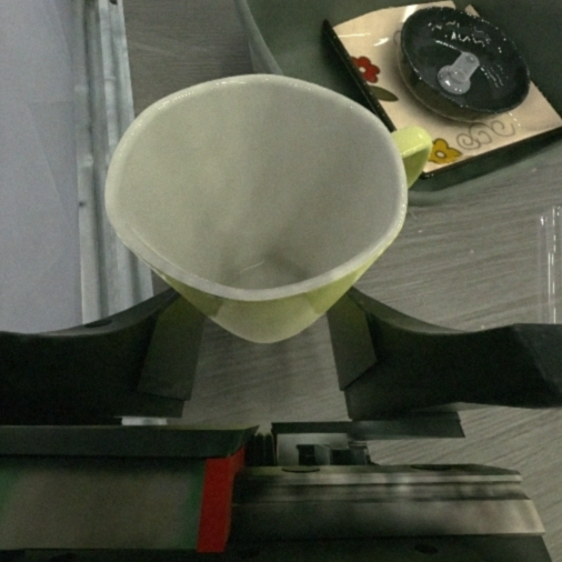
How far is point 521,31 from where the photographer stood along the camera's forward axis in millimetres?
284

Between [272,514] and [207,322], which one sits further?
[207,322]

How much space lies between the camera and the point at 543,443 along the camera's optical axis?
198 millimetres

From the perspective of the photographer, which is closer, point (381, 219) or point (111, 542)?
point (111, 542)

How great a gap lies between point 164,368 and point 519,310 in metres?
0.302

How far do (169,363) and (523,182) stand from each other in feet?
1.289

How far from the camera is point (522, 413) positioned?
202mm

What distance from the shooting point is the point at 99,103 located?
0.878 ft

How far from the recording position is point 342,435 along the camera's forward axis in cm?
7.2

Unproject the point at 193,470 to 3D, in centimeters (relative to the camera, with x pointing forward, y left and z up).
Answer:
(2.8, 1.0, -2.2)

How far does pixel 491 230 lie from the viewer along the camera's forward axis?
0.248 m

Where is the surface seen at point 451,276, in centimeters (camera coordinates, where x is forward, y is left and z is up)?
(22.6, -16.1, 0.5)

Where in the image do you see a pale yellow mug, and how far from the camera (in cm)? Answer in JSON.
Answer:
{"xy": [238, 181], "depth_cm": 11.2}

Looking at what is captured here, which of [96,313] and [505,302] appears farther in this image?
[505,302]

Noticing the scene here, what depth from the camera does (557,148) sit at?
17.9 cm

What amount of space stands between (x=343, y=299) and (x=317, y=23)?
307 millimetres

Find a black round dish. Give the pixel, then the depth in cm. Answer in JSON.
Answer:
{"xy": [437, 40], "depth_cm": 28.8}

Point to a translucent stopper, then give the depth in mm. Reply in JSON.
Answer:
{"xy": [455, 83], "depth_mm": 268}

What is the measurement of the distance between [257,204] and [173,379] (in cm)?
9.3

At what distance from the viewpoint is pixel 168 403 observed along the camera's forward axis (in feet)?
0.326
